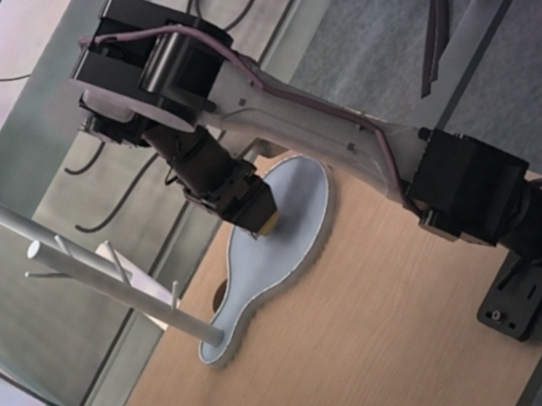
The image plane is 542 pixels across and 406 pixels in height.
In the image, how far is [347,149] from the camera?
1495 millimetres

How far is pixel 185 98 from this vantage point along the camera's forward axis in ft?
4.928

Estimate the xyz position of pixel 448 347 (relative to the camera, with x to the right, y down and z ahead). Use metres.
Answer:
(0.168, 0.137, 1.620)

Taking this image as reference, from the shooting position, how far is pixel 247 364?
1.863 m

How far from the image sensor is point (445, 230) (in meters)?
1.489

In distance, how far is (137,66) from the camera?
5.139 feet

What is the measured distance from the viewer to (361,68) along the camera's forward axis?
121.28 inches

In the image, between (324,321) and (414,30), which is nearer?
(324,321)

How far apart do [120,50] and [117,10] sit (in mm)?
43

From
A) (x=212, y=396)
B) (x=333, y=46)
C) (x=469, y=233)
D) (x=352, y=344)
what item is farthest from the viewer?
(x=333, y=46)

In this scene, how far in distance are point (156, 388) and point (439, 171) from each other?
2.044 ft

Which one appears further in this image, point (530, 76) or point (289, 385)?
point (530, 76)

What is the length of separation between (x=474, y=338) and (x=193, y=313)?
1.592 feet

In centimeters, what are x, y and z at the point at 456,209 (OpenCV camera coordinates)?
(16.1, 0.5, 147.8)

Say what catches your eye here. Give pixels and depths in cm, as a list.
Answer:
- light blue stand (309, 181): 190.2 cm

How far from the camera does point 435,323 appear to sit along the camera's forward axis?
5.409 ft

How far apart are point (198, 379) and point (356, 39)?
133.0 centimetres

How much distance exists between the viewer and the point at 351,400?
1697 millimetres
